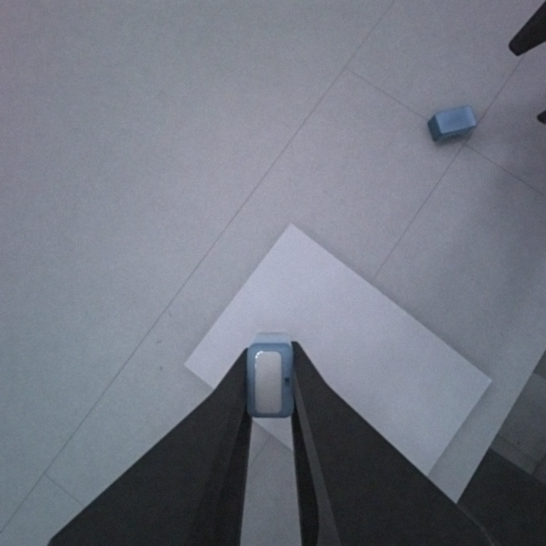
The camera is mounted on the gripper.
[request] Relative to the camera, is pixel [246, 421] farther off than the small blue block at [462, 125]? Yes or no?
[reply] No
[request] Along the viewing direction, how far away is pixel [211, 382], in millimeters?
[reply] It's about 166 mm away.
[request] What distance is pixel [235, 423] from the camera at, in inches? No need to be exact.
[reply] It's 3 in away.
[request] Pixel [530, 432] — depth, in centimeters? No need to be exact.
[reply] Around 61 cm.
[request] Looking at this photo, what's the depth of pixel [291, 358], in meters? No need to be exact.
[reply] Around 0.09 m.
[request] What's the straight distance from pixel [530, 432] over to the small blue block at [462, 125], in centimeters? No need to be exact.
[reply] About 74 cm, straight-line.
